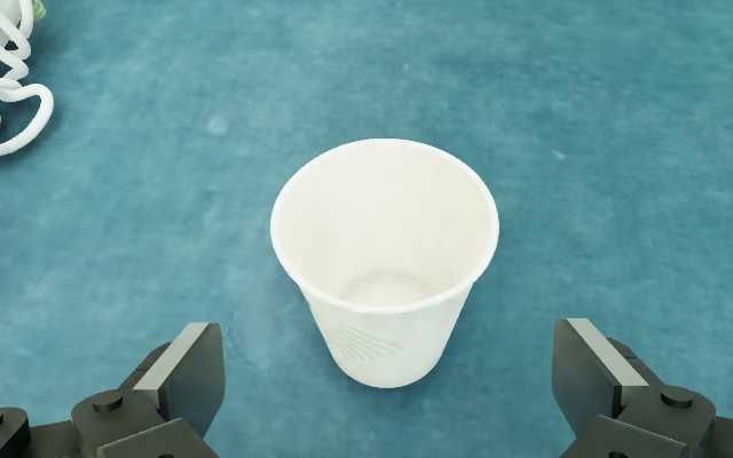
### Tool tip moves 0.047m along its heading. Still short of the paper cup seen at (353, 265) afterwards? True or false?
true

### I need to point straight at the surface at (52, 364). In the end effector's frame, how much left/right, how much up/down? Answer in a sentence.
The sideways and vertical offset from the gripper's axis to the surface at (52, 364) is 0.148m left and 0.051m down.

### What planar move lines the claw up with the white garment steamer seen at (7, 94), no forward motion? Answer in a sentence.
Getting the TCP in line with the white garment steamer seen at (7, 94) takes 0.220m left and 0.067m up.

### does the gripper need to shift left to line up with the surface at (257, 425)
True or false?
true

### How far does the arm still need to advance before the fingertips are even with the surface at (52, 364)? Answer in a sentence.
For the fingertips to be even with the surface at (52, 364), the arm must advance 0.087m.

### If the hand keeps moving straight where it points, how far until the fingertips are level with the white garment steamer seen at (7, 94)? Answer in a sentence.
The remaining forward travel before the fingers are even with the white garment steamer seen at (7, 94) is 0.192m.

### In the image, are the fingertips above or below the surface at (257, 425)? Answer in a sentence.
The fingertips appear above the surface at (257, 425) in the image.

